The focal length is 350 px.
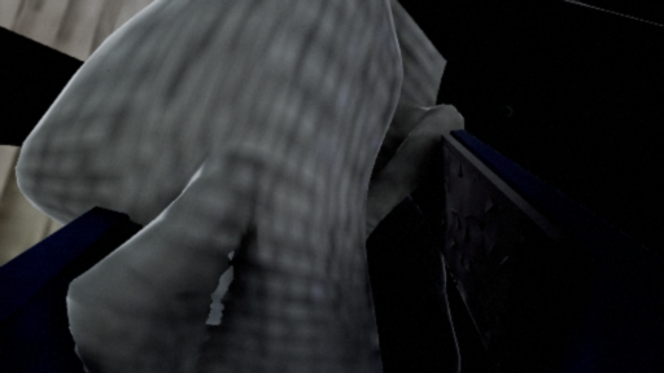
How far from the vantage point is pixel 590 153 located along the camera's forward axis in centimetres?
26.2

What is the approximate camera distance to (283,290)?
0.041 meters

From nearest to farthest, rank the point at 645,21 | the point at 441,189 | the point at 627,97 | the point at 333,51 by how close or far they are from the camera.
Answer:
the point at 333,51 < the point at 441,189 < the point at 627,97 < the point at 645,21

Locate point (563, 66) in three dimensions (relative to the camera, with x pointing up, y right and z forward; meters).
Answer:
(0.096, 0.185, 0.276)

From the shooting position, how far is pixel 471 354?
0.237 meters

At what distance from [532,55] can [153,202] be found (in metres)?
0.319

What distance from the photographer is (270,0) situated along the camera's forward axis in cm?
5.0

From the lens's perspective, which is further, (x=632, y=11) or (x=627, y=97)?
(x=632, y=11)

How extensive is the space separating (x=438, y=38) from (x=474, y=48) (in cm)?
2.9

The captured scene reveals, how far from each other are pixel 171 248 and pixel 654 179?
0.339 meters

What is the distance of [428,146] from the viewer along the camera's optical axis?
0.082m

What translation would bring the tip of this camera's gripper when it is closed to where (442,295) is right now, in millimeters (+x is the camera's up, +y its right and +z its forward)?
(-36, 32, 16)

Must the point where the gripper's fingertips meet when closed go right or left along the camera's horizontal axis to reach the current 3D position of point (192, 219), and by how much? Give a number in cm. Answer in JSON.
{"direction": "left", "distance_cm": 1.6}

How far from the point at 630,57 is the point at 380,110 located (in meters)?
0.335

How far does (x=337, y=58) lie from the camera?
5.0 cm

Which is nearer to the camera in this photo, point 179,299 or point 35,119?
point 179,299

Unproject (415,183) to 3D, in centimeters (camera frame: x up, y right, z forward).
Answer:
(0.1, 2.1, 8.6)

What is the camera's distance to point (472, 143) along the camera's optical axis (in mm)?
72

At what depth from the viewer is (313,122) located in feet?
0.144

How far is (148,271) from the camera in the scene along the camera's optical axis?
30 millimetres

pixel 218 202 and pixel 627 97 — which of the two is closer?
pixel 218 202

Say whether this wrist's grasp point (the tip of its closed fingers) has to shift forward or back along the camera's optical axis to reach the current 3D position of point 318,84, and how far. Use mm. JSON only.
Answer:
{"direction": "back", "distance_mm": 43}

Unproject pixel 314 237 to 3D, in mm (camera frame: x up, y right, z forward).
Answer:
(-6, -2, 41)

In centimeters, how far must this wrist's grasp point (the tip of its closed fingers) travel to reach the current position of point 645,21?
35.8

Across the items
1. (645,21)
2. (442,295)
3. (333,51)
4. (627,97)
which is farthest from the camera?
(645,21)

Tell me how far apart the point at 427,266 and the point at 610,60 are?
28.8 cm

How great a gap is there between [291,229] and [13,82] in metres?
0.215
